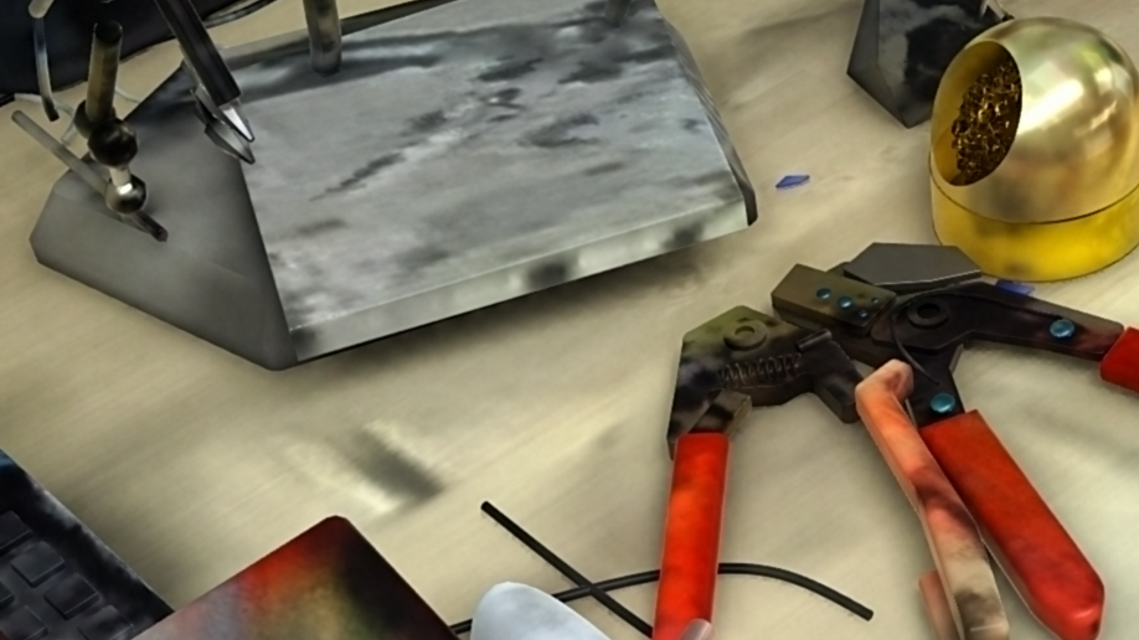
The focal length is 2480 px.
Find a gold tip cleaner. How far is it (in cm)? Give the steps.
Position in the image: (1065, 164)
Edges: (1041, 14), (1041, 282)
Span in the image = 282 - 14 = 268 px
True span ~ 7.8 cm
Depth = focal length * true span / span in the image = 2480 * 7.8 / 268 = 72.2 cm
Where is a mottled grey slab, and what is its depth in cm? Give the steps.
Position in the image: (371, 212)
Edges: (255, 215), (693, 86)
Span in the image = sqrt((693 - 255)**2 + (215 - 86)**2) = 457 px
True span ~ 14.1 cm
Depth = focal length * true span / span in the image = 2480 * 14.1 / 457 = 76.5 cm
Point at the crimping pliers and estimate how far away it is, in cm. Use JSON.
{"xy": [763, 370], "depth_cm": 71.9}
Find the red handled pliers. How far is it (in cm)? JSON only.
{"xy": [1008, 500], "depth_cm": 66.1}
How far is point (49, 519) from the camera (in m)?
0.669
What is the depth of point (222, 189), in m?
0.790
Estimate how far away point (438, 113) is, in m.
0.781
